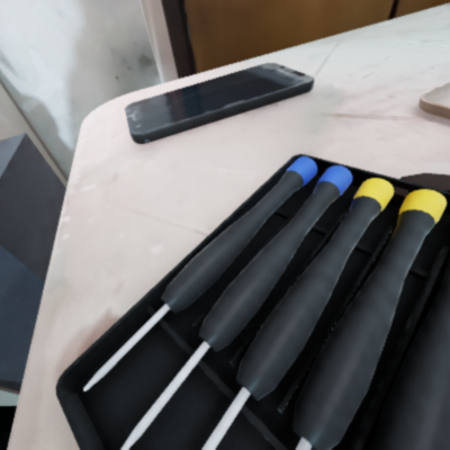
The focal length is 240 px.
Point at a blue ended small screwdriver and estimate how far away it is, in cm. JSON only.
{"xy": [268, 267], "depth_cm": 7.1}
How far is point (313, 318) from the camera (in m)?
0.061
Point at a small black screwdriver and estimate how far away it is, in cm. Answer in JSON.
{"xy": [408, 423], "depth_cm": 4.4}
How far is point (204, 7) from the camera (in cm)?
30.2
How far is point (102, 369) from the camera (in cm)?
6.4
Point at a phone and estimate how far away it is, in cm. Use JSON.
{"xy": [181, 117], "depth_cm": 17.1}
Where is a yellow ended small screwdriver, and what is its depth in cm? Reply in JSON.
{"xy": [289, 317], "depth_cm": 6.0}
